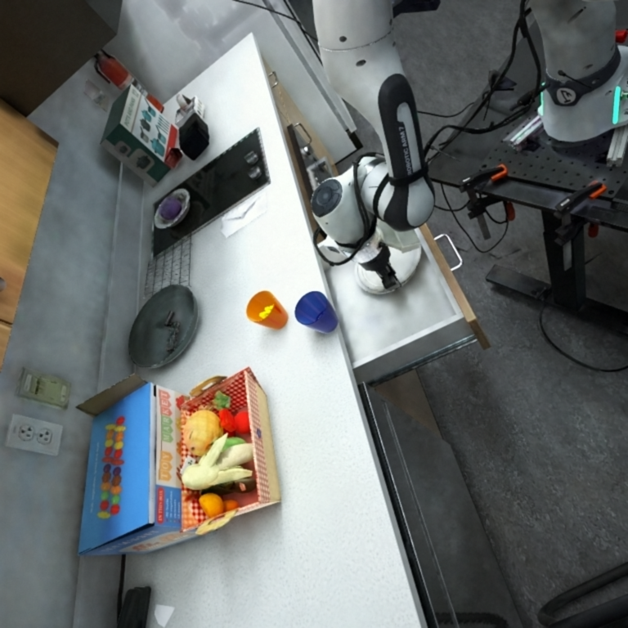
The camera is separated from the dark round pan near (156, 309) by 51.0in.
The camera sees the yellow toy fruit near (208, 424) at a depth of 33.5in.
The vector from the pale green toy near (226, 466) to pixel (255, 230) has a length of 26.5in.
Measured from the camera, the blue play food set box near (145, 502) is 29.9in away.
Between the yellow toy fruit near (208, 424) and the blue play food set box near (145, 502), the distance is 6.8in.
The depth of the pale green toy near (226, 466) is 32.0in.
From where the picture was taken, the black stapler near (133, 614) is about 33.2in away.
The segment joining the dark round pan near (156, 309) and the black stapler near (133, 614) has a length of 30.2in.
